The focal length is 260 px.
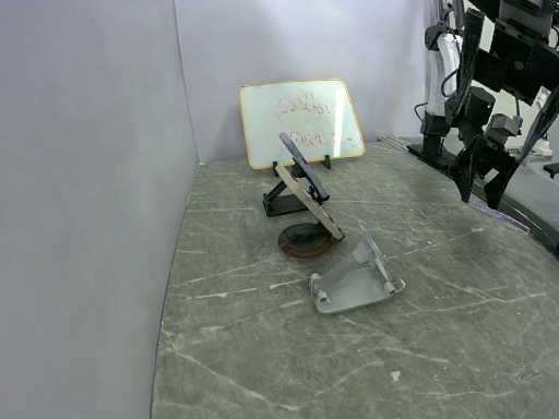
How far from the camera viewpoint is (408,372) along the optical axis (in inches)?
8.61

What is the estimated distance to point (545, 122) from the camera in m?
0.145

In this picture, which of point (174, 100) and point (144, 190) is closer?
point (144, 190)

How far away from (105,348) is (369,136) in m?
1.057

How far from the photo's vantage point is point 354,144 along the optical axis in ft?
2.405

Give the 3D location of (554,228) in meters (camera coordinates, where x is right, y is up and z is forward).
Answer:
(0.651, -0.045, 0.356)

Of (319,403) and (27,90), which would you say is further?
(319,403)

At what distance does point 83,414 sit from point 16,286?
0.115m

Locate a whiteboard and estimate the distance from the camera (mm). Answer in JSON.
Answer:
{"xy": [331, 118], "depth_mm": 738}

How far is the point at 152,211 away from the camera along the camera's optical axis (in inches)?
15.41

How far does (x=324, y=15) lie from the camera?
2.381ft

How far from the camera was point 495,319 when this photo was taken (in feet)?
0.795

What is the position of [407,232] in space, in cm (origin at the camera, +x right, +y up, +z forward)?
(23.7, -4.3, 43.4)

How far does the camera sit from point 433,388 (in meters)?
0.193

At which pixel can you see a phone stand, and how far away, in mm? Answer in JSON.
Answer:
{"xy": [312, 241], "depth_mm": 427}

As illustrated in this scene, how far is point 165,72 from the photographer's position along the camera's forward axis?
530mm

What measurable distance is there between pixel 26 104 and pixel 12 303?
146mm

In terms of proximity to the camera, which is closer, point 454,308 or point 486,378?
point 486,378

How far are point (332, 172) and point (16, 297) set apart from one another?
692mm
